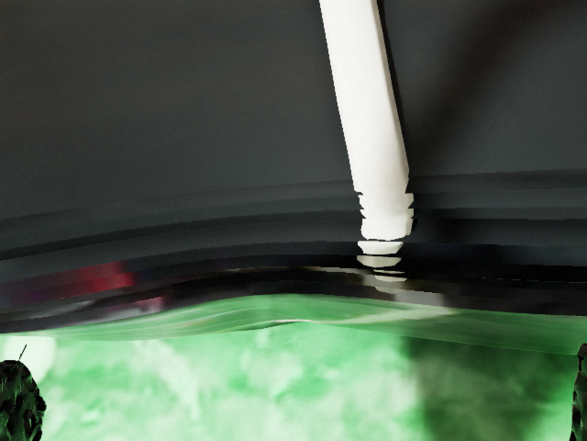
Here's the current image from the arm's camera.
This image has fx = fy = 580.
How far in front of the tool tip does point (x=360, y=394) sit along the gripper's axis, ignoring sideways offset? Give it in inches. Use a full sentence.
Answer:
Point (x=360, y=394) lies ahead of the gripper tips, along the gripper axis, by 1.3 inches.
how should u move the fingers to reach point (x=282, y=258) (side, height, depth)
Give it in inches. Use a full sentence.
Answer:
To touch point (x=282, y=258), the robot must shift its gripper 0.1 inches left, 0.8 inches up and 0.3 inches forward.
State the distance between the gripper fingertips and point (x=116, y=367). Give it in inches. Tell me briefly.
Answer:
Right now, point (x=116, y=367) is 2.9 inches from the gripper tips.
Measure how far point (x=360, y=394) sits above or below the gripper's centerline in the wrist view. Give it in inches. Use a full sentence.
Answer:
The vertical component of point (x=360, y=394)'s offset from the gripper axis, in the wrist image, is 1.5 inches down.
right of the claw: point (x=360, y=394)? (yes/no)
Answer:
yes
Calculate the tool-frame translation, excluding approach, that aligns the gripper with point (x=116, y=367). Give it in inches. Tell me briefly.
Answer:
Shift 1.9 inches left and 1.5 inches down.
